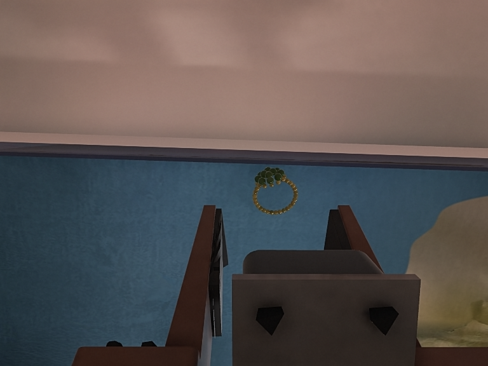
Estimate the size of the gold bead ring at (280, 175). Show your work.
Actual size ~ 2.0 cm
Opposite edges: (253, 190), (297, 190)
Apparent size = 297 - 253 = 44 px
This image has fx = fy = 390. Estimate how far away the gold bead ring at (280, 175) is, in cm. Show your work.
Depth = focal length * actual size / apparent size = 390 * 2.0 / 44 = 17.7 cm
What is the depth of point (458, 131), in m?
0.176
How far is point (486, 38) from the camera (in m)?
0.162
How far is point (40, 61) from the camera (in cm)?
16.6
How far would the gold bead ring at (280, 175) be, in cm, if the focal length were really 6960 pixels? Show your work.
Depth = focal length * actual size / apparent size = 6960 * 2.0 / 44 = 316.4 cm
